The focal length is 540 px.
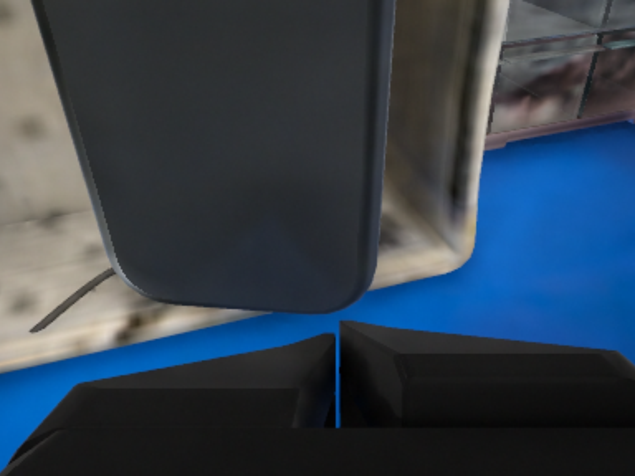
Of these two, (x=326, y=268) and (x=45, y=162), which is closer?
(x=326, y=268)

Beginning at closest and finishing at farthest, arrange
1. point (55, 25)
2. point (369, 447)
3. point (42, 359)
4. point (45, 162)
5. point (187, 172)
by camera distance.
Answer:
1. point (369, 447)
2. point (55, 25)
3. point (187, 172)
4. point (42, 359)
5. point (45, 162)

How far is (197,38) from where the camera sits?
15.0 centimetres

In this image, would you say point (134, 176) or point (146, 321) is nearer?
point (134, 176)

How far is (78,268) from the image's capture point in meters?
0.233

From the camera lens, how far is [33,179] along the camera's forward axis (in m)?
0.250

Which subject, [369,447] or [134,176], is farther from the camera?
[134,176]

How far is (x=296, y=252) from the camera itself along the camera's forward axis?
18.8cm

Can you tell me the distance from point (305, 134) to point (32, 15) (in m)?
0.132

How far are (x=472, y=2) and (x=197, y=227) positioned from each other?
121 millimetres

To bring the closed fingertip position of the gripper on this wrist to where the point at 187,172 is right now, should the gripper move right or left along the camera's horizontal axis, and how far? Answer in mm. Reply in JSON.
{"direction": "left", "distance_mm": 46}

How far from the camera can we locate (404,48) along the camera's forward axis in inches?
9.15

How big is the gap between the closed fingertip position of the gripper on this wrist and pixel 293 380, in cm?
7.3

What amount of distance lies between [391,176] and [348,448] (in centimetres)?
24.6

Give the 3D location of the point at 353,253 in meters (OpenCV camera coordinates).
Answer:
(0.012, 0.005, 0.185)

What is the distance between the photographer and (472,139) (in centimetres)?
20.7

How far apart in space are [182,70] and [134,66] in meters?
0.014

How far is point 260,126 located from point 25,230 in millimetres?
154

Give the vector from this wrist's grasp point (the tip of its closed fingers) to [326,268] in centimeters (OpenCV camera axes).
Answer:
(-0.1, -1.5, 7.5)

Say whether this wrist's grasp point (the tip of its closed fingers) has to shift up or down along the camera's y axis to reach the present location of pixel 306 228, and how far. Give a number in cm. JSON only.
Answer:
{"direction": "up", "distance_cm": 2.9}

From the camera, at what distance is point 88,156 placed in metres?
0.178

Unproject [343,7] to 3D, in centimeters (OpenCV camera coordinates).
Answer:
(0.7, -6.0, 13.9)

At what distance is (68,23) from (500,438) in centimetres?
16.1

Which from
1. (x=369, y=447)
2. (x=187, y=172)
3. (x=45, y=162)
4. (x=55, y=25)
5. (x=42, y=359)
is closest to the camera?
(x=369, y=447)

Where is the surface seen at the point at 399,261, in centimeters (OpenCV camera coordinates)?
(3.6, 1.0, 23.5)

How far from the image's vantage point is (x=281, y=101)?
15.7 centimetres

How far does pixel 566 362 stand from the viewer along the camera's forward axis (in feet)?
0.125
